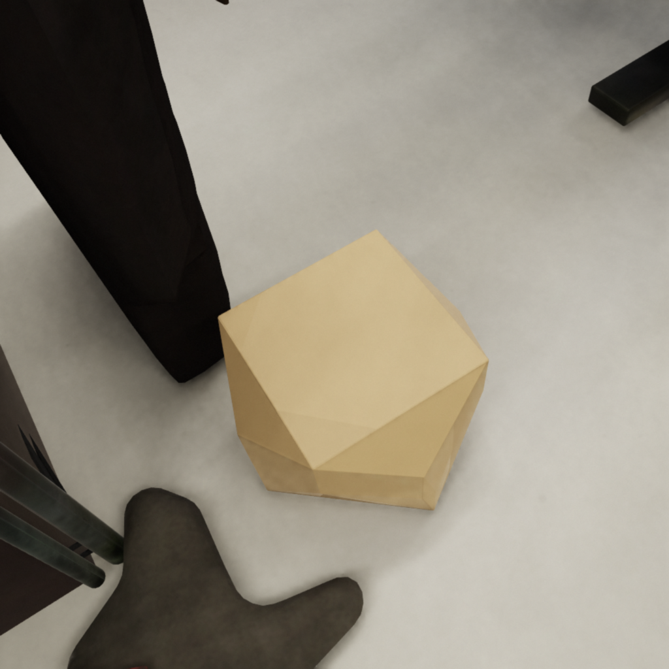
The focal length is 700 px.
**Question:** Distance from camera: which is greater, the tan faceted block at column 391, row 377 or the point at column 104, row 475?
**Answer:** When the tan faceted block at column 391, row 377 and the point at column 104, row 475 are compared by camera distance, the farther is the point at column 104, row 475.

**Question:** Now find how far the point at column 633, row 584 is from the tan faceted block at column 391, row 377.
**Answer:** The point at column 633, row 584 lies at a distance from the tan faceted block at column 391, row 377 of about 31.0 centimeters.

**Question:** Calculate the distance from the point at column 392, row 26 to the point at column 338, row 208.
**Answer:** The direct distance between the point at column 392, row 26 and the point at column 338, row 208 works out to 39.1 centimeters.

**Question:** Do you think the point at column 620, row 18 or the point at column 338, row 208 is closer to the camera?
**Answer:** For the point at column 620, row 18 versus the point at column 338, row 208, closer to the camera is the point at column 338, row 208.

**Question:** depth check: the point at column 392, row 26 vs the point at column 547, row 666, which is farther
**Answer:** In this photo, of the point at column 392, row 26 and the point at column 547, row 666, the more distant one is the point at column 392, row 26.

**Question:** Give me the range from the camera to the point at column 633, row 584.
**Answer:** Measured from the camera, the point at column 633, row 584 is 65.2 centimeters away.

